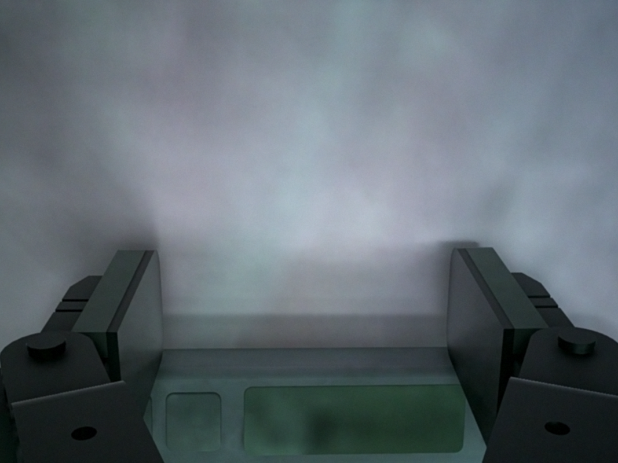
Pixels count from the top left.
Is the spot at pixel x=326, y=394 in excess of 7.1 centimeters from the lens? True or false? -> true
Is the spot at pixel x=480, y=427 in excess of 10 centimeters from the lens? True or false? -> true
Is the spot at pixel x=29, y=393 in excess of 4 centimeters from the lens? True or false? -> true
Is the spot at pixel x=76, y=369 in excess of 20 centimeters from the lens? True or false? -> false
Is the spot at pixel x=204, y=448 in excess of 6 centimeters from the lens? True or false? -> true
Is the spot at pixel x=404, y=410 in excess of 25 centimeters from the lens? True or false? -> false
